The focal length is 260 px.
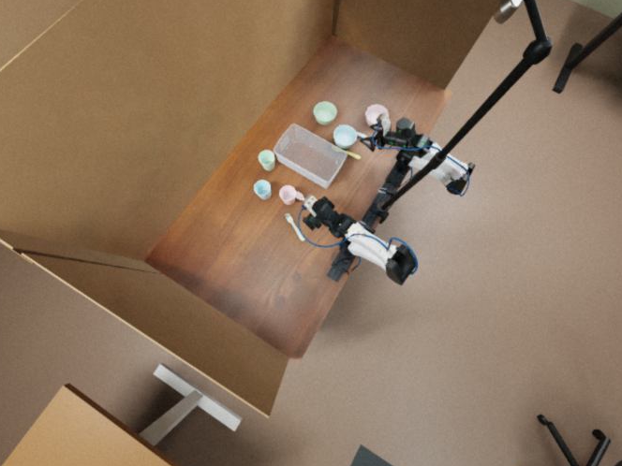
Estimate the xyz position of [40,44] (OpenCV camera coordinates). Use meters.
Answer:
(-0.546, -0.382, 0.544)

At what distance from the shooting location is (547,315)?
184.3 cm

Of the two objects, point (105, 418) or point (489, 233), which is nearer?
point (105, 418)

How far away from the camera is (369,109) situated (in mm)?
1363

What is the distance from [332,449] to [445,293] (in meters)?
1.291

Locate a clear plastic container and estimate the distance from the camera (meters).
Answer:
(303, 149), 1.335 meters

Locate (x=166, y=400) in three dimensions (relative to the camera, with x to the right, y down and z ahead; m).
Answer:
(-0.945, 1.098, 1.722)

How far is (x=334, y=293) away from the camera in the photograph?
1164mm

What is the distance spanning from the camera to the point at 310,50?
1.427 m

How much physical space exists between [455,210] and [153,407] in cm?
256.6

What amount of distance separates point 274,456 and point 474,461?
50.16 inches

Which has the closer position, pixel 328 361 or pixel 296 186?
pixel 296 186

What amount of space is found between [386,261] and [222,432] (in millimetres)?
1673

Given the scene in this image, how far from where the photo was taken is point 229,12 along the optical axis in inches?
34.62

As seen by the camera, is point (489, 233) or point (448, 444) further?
point (489, 233)

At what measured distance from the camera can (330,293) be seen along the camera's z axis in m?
1.164

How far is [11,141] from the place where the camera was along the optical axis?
586 millimetres

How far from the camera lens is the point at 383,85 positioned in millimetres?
1435
